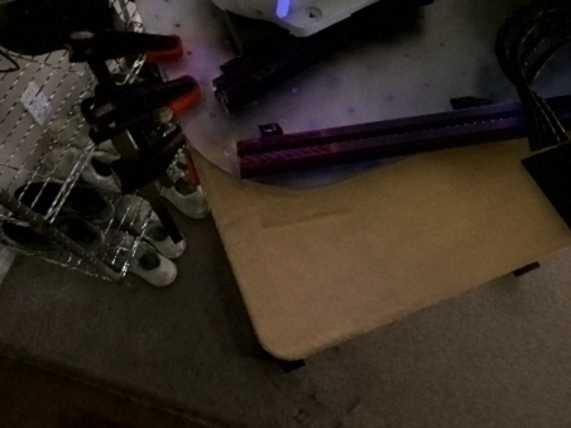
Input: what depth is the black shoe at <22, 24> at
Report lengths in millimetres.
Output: 752 mm
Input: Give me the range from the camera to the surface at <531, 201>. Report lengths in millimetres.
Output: 358 mm
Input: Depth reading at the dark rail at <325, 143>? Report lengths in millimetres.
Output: 338 mm
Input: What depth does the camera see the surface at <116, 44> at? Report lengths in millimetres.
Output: 356 mm
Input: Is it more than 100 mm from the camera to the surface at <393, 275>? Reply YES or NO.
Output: YES
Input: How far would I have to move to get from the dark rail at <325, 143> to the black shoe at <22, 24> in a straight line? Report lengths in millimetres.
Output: 778 mm
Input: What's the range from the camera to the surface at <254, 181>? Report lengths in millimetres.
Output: 339 mm
